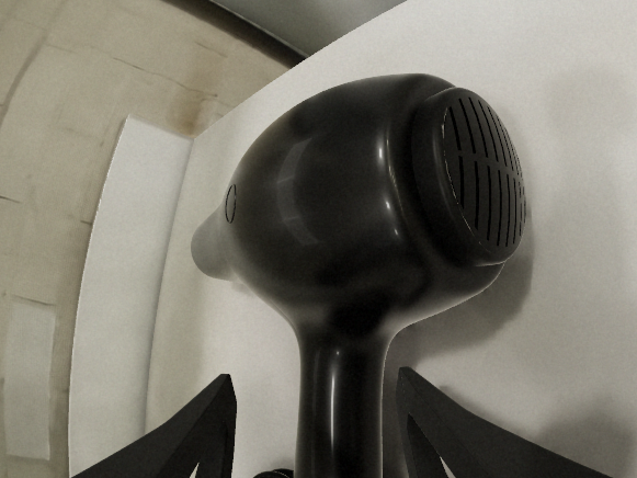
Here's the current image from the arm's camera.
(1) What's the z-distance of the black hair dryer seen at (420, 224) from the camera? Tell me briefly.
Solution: About 7.5 cm from the camera.
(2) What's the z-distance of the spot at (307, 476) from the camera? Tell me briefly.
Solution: About 11.4 cm from the camera.
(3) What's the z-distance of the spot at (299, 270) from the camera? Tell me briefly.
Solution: About 9.3 cm from the camera.
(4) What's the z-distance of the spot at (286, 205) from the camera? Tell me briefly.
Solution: About 8.9 cm from the camera.
